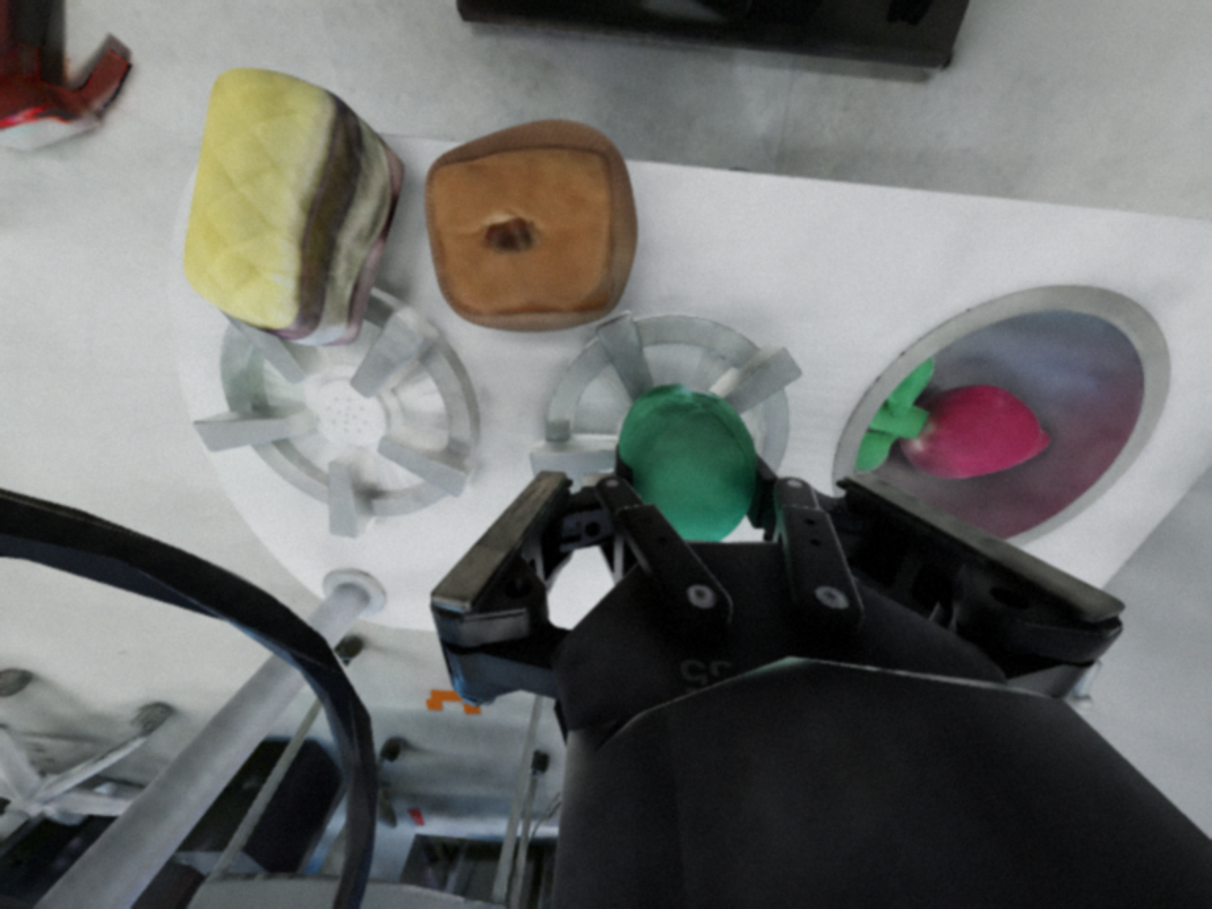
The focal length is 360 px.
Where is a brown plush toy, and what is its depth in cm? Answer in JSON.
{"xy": [556, 253], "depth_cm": 11.7}
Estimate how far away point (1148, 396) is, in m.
0.186
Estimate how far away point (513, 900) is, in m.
0.870
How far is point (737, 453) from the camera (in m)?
0.131
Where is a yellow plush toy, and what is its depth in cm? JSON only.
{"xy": [286, 160], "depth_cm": 11.4}
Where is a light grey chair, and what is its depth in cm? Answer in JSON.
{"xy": [145, 725], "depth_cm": 102.9}
